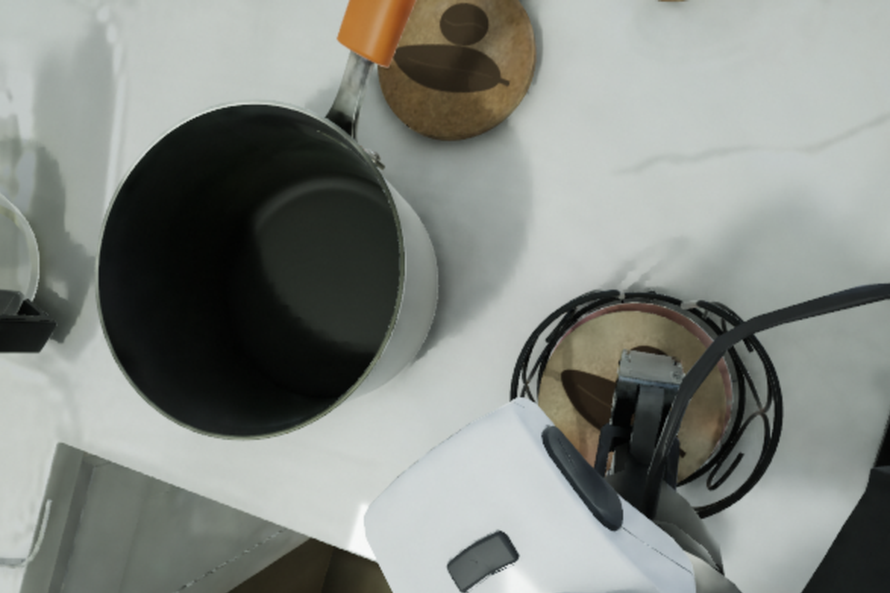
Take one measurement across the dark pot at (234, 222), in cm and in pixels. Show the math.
Physical span: about 16.8 cm
Opposite edges: (98, 236), (413, 211)
Apparent span = sqrt((413 - 98)^2 + (236 - 211)^2) = 316 px
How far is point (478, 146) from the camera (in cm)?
42.7
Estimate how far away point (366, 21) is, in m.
0.309
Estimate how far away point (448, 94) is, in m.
0.422
